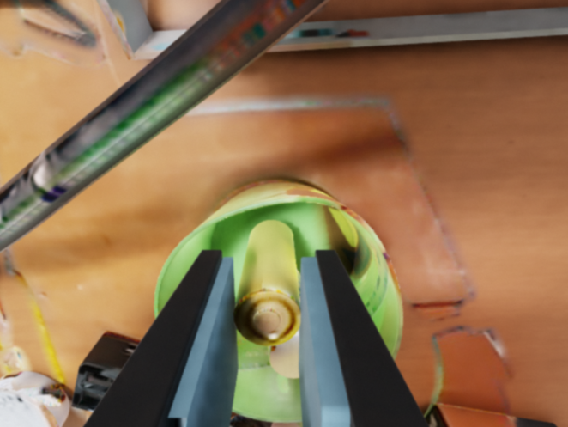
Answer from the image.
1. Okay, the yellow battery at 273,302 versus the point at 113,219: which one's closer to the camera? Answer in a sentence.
The yellow battery at 273,302 is the nearer one.
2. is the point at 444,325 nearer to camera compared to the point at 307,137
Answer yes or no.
no
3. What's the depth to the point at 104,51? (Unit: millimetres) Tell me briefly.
Roughly 112 mm.
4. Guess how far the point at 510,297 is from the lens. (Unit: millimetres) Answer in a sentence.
The point at 510,297 sits about 141 mm away.
